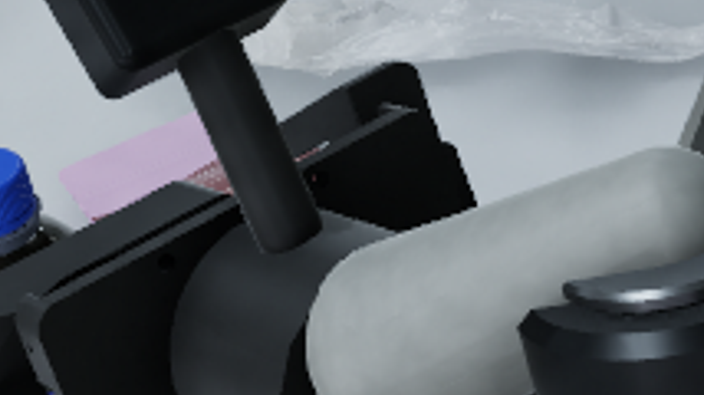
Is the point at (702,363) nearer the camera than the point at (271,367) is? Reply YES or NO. YES
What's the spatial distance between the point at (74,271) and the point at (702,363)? About 0.143 m apart.
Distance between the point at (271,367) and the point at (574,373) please Looks like 0.066 m.
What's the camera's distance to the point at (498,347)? The point at (498,347) sits about 0.296 m away.
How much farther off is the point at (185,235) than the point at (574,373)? Depth difference is 0.073 m.
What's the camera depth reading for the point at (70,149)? Looks like 0.851 m.
